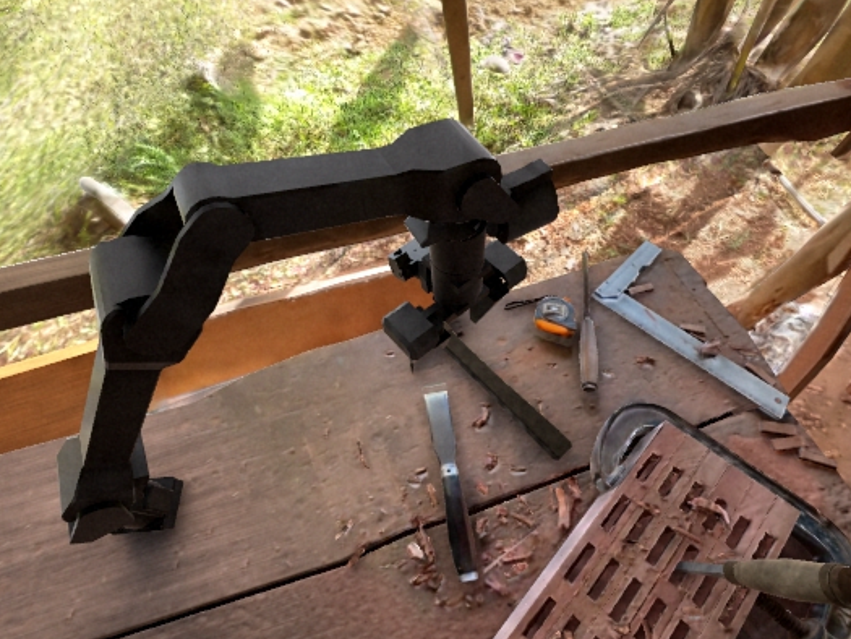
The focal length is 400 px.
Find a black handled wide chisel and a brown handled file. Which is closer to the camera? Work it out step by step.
Black handled wide chisel: pixel (448, 445), depth ≈ 54.3 cm
Brown handled file: pixel (587, 325), depth ≈ 61.4 cm
Comparison: 54.3 < 61.4
Answer: black handled wide chisel
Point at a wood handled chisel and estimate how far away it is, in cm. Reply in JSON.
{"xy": [837, 581], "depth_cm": 25.0}
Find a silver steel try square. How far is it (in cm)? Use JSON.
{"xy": [671, 338], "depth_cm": 61.0}
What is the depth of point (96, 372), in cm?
32.3
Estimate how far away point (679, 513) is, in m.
0.433
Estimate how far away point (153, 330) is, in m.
0.263
